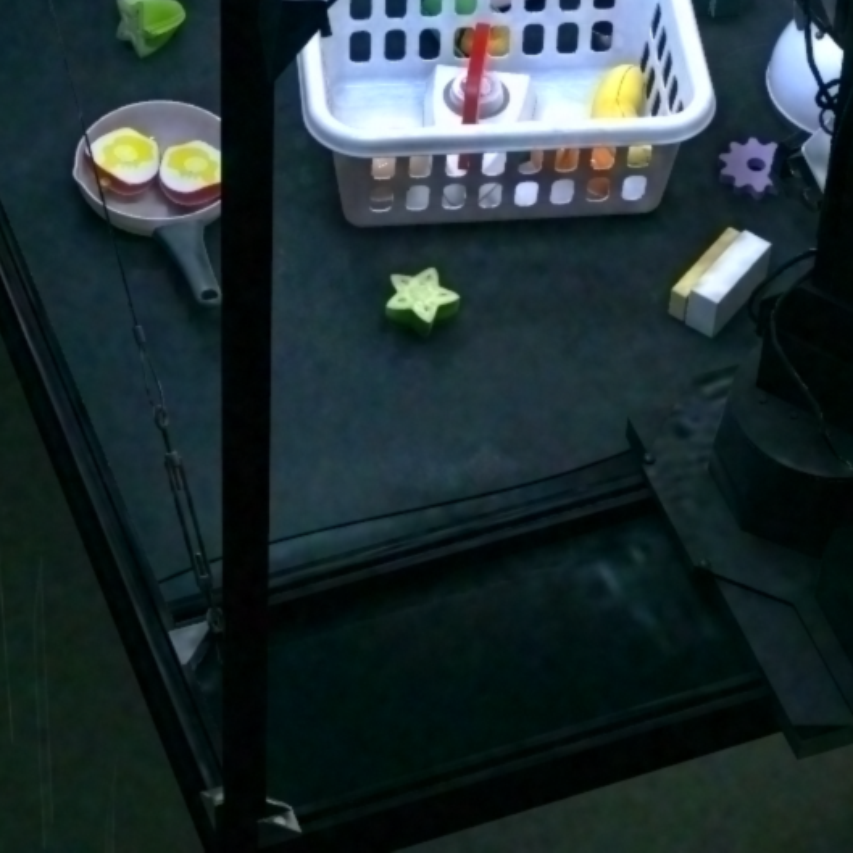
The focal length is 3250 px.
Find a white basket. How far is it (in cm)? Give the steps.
Pixel: (345, 121)
Endpoints: (300, 89), (707, 70)
Apparent size = √((707 - 300)² + (89 - 70)²) = 407 px
Physical size ≈ 27.9 cm
Distance from the camera = focal length × physical size / apparent size = 3250 × 27.9 / 407 = 222.8 cm
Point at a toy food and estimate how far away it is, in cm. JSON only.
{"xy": [202, 166], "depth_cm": 225.5}
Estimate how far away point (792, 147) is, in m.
2.19
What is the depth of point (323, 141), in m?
2.17
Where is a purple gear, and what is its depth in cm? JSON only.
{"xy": [761, 186], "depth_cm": 229.4}
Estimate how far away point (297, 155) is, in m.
2.31
